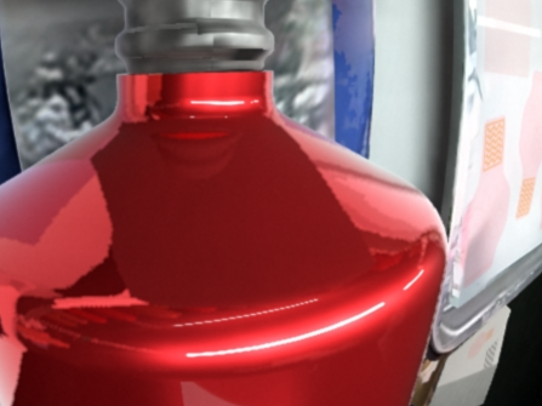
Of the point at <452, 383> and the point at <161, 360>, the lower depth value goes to the point at <161, 360>.
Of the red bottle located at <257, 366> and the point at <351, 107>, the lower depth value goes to the red bottle located at <257, 366>.
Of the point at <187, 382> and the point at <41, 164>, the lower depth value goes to the point at <187, 382>.
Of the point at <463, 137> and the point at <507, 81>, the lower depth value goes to the point at <463, 137>.
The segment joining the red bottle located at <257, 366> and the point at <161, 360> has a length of 8 mm.
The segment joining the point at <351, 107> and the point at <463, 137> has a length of 59 mm.
